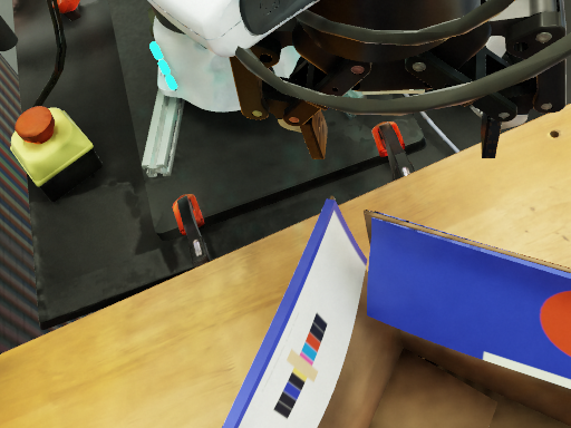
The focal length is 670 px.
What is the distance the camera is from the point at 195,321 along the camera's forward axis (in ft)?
1.925

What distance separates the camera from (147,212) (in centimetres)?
76.5

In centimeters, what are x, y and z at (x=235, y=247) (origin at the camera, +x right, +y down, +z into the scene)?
(-5.3, 3.6, 71.5)

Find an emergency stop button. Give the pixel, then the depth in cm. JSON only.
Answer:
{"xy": [71, 155], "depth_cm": 76.4}

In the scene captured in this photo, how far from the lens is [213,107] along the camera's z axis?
74.1 centimetres

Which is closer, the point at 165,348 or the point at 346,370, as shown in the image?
the point at 346,370

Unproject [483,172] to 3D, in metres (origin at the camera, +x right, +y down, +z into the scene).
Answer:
(0.177, -0.038, 0.601)

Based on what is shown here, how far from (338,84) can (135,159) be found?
548 mm

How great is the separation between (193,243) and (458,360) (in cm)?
29.8

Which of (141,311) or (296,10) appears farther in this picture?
(141,311)

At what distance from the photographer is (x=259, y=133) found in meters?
0.773

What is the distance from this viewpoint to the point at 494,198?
1.919ft

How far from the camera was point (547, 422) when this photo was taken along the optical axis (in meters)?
0.480

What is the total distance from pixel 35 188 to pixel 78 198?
6.6 cm

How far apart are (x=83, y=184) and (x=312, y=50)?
575 millimetres

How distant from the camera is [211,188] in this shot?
0.747 m

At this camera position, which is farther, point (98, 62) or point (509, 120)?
point (98, 62)

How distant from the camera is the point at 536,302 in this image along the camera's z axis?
32.2cm
